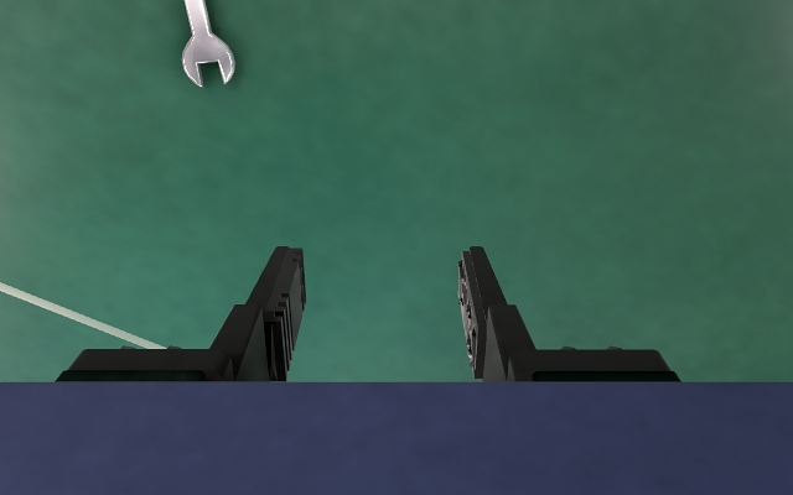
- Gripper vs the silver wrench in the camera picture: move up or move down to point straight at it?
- Up
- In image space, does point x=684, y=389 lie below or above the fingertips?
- Below
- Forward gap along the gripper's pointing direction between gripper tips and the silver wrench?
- 62 mm
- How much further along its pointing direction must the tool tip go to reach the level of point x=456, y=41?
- 68 mm
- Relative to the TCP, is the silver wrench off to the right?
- No
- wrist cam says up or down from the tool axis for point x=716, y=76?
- Up
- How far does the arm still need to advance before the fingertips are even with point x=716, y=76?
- 70 mm
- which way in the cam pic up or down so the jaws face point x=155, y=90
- Up
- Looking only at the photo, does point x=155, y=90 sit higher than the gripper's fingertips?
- Yes
